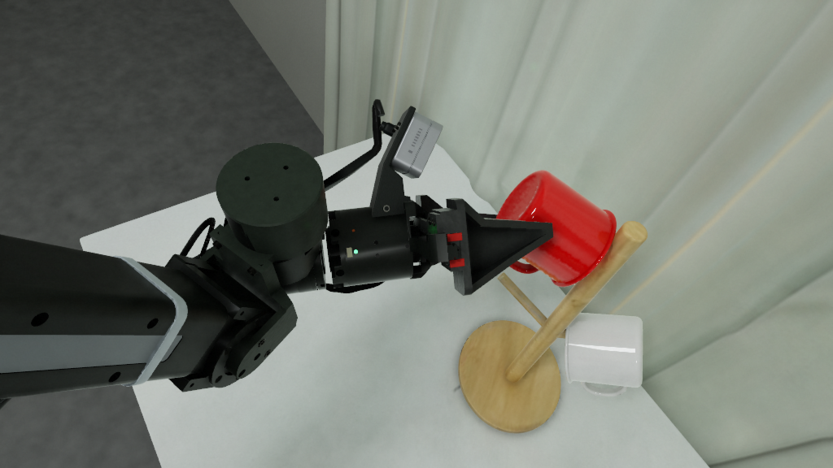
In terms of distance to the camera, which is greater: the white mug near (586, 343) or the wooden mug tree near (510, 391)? The wooden mug tree.
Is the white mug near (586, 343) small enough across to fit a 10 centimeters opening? Yes.
